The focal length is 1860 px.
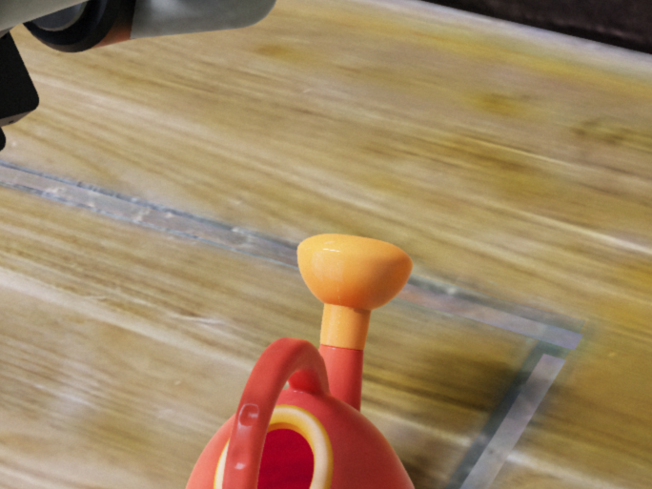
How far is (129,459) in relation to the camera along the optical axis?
39.21 inches

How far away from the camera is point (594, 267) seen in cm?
106.5

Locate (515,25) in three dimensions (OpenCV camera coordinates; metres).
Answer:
(0.126, -0.146, 1.242)

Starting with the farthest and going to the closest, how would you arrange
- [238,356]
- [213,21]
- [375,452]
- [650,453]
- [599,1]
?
[599,1], [238,356], [650,453], [375,452], [213,21]

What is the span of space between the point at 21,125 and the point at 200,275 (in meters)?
0.200

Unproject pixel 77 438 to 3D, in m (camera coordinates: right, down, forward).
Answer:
(-0.135, 0.105, 1.012)

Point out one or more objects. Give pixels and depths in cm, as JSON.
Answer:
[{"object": "red watering can", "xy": [323, 475], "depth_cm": 85.5}]

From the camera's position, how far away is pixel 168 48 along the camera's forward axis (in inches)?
49.81

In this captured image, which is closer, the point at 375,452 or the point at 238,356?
the point at 375,452

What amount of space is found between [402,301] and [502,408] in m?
0.101

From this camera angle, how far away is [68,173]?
117.8cm

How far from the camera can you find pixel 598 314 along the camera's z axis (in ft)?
3.405

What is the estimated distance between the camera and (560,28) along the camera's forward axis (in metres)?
1.263

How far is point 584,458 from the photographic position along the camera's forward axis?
96.3 centimetres

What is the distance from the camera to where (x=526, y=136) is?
45.54 inches

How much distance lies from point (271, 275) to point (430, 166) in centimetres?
13.0

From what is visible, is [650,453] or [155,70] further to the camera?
[155,70]

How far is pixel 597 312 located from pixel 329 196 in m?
0.190
